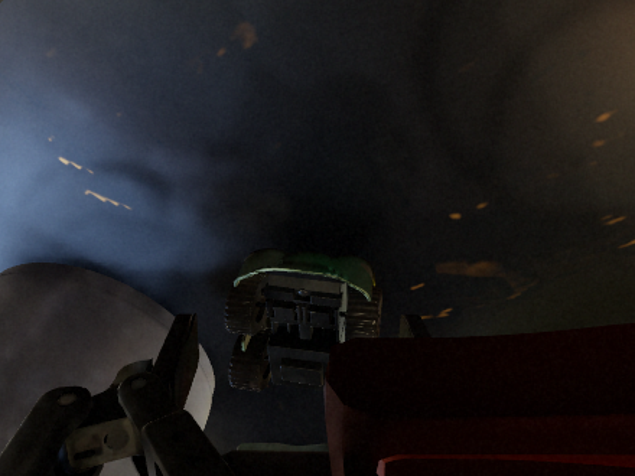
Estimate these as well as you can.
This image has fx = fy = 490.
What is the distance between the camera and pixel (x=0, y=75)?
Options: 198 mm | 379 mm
198 mm
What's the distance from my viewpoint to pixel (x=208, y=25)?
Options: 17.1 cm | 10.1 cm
17.1 cm
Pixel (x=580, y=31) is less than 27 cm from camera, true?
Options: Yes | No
Yes
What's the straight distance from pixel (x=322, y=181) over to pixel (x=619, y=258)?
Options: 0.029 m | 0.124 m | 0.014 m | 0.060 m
0.124 m
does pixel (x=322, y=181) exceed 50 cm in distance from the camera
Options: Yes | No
No
